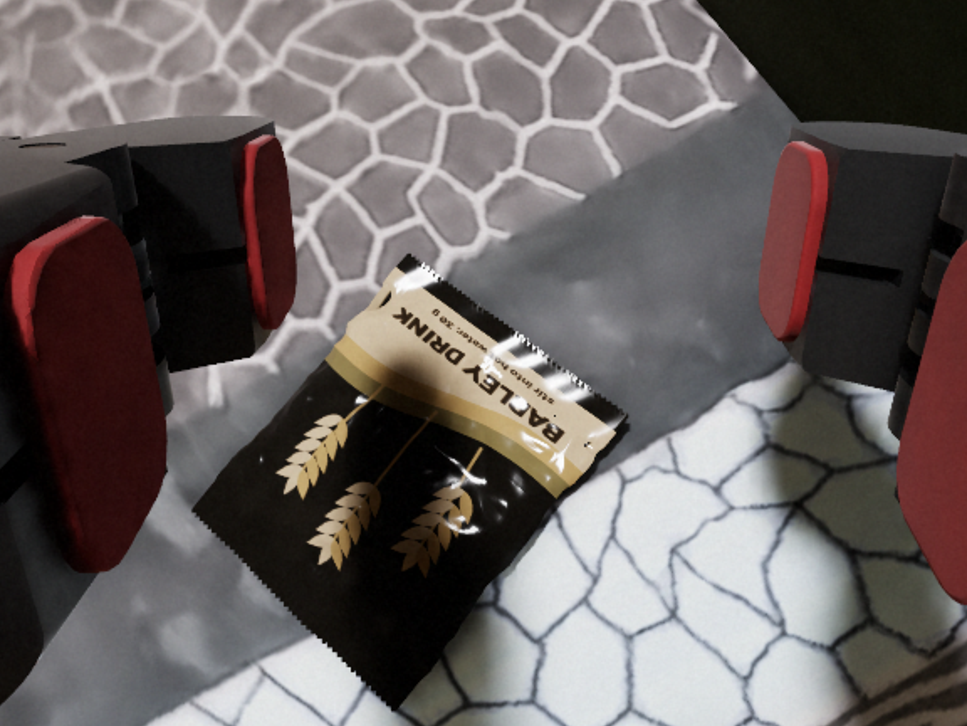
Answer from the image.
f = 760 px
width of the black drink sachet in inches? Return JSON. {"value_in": 4.8}
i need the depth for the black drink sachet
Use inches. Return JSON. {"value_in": 9.8}
